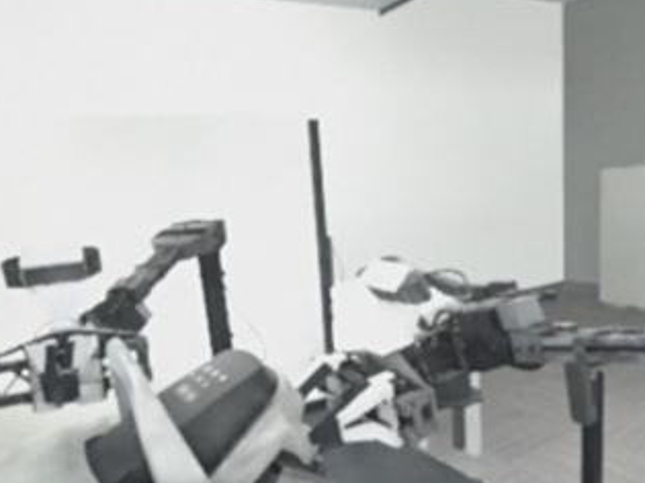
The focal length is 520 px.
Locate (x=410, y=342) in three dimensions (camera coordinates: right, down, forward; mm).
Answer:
(80, 108, 527)

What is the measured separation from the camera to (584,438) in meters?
0.75

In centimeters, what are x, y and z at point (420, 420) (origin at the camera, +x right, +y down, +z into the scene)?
(7.8, 16.2, 45.5)

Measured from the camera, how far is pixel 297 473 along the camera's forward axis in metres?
0.42

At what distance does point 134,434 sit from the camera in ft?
1.26

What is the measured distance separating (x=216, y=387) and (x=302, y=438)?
104 millimetres

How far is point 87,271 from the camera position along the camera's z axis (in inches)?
19.53

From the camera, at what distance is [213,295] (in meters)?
0.89

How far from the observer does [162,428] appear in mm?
347

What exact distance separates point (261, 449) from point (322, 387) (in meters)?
0.18

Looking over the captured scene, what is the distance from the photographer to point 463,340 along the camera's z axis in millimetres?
541

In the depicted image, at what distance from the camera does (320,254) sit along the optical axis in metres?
1.18

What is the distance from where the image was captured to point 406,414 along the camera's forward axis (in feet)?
1.46

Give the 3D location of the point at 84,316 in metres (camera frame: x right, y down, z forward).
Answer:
(-0.282, 0.094, 0.573)
